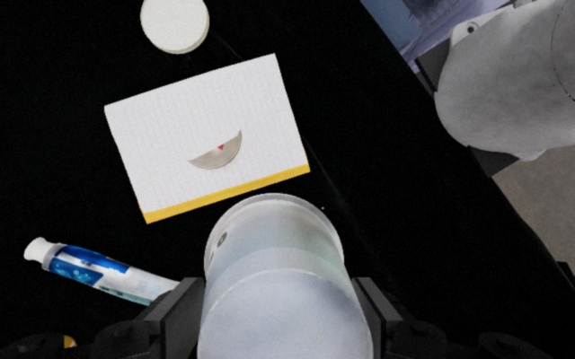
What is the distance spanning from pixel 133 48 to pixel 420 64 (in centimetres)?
34.7

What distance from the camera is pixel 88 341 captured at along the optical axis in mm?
366

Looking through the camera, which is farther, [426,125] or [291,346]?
[426,125]

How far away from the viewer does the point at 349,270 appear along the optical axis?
1.199 ft

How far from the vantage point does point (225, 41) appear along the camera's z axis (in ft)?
1.17

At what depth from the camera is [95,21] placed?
35.4cm

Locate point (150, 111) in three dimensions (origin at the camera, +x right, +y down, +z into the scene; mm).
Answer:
(-159, -79, 340)

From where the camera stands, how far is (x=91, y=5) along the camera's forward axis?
1.160 ft

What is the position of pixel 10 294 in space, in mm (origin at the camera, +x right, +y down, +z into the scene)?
(-344, 143, 363)

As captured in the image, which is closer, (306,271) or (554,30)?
(306,271)

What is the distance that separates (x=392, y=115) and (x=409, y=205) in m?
0.11

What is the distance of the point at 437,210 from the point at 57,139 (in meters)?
0.48

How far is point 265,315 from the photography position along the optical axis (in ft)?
0.30

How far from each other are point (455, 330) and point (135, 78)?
0.51m

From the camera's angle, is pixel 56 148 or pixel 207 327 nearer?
pixel 207 327

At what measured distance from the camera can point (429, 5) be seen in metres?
0.48

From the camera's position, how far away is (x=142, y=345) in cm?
7.0

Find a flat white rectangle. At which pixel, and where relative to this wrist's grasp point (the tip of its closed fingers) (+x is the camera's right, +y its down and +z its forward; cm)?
[194, 130], offset (-10.5, -10.7, 22.4)
